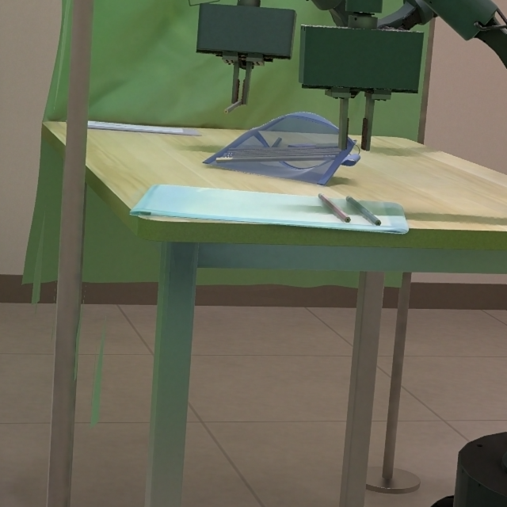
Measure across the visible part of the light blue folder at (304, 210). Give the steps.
True span ≈ 33.4 cm
Endpoints: (141, 199), (404, 217)
Apparent span = √((404 − 141)² + (217 − 199)²) = 264 px
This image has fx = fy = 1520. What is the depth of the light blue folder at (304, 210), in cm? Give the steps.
Distance = focal length × true span ÷ apparent span = 1520 × 33.4 ÷ 264 = 192.3 cm
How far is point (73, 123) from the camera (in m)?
1.581
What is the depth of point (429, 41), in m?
3.022
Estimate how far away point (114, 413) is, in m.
3.549
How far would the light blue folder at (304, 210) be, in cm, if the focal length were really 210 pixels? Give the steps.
Distance = focal length × true span ÷ apparent span = 210 × 33.4 ÷ 264 = 26.6 cm
